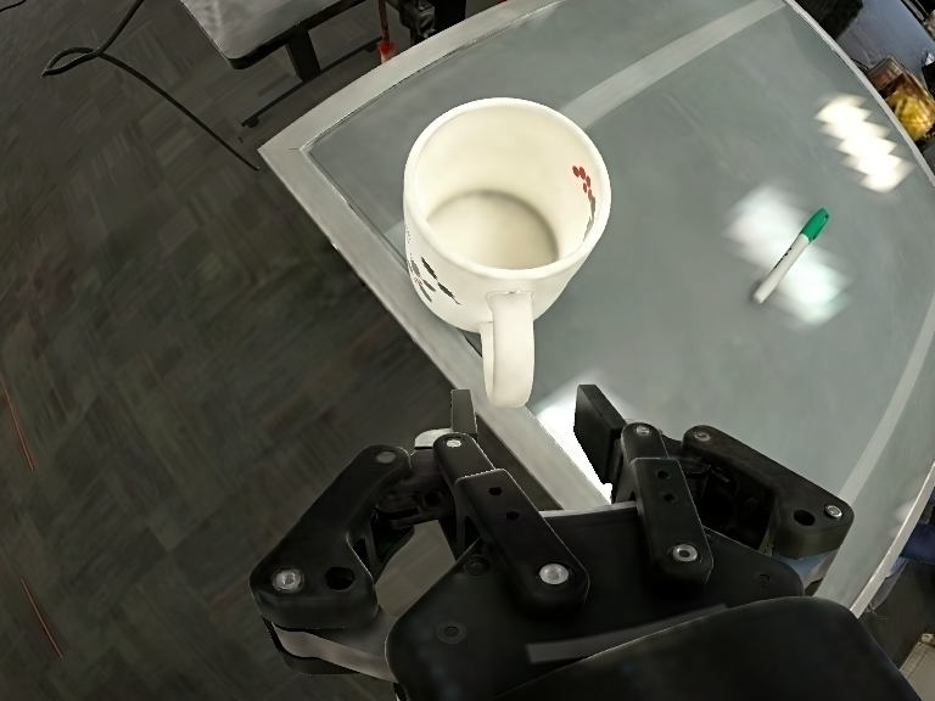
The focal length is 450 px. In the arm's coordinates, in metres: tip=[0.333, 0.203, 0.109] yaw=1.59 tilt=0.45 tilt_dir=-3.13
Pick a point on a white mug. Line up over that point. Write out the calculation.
White mug: at (496, 194)
Going straight down, the gripper lands at: (510, 407)
Offset right in the picture ≈ 0.008 m, after correcting for the viewing angle (in raw pixels, the point is left of the landing spot)
Offset up in the picture ≈ 0.135 m
Picture right, in the arm's axes = (cos(yaw), sin(yaw)) = (cos(1.59), sin(1.59)) = (-0.019, 1.000)
Picture up, in the arm's axes = (-sin(yaw), cos(yaw)) = (-1.000, -0.019)
Move = offset right × picture right + offset up × picture up = 0.008 × (-0.019, 1.000) + 0.135 × (-1.000, -0.019) = (-0.135, 0.005) m
Goal = tip + move = (0.333, 0.203) + (-0.135, 0.005) = (0.198, 0.208) m
Length of the move = √((-0.135)² + 0.005²) = 0.135 m
Lined up already (within 0.02 m)? 0.135 ≥ 0.02, so no
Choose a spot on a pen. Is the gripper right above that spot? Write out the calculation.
Pen: at (795, 253)
Going straight down, the gripper lands at: (510, 407)
Offset right in the picture ≈ 0.248 m
Offset up in the picture ≈ 0.103 m
Picture right, in the arm's axes = (cos(yaw), sin(yaw)) = (cos(1.59), sin(1.59)) = (-0.019, 1.000)
Picture up, in the arm's axes = (-sin(yaw), cos(yaw)) = (-1.000, -0.019)
Move = offset right × picture right + offset up × picture up = 0.248 × (-0.019, 1.000) + 0.103 × (-1.000, -0.019) = (-0.108, 0.246) m
Goal = tip + move = (0.333, 0.203) + (-0.108, 0.246) = (0.225, 0.449) m
Length of the move = √((-0.108)² + 0.246²) = 0.269 m
Lined up (within 0.02 m)? 0.269 ≥ 0.02, so no
